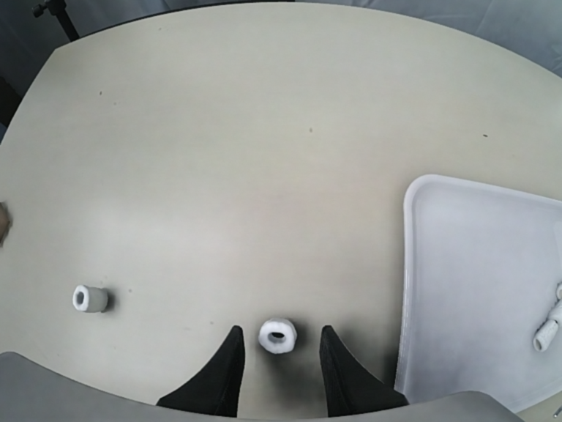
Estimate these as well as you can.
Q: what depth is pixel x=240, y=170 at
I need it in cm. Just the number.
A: 19.0
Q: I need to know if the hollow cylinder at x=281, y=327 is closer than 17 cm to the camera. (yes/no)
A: yes
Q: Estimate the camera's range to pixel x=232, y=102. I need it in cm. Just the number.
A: 21.2
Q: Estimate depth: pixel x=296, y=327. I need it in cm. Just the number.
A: 15.4
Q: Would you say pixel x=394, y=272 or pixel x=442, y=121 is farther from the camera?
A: pixel x=442, y=121
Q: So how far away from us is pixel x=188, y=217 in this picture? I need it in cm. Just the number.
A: 17.9
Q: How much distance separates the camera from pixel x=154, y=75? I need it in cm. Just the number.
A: 23.0
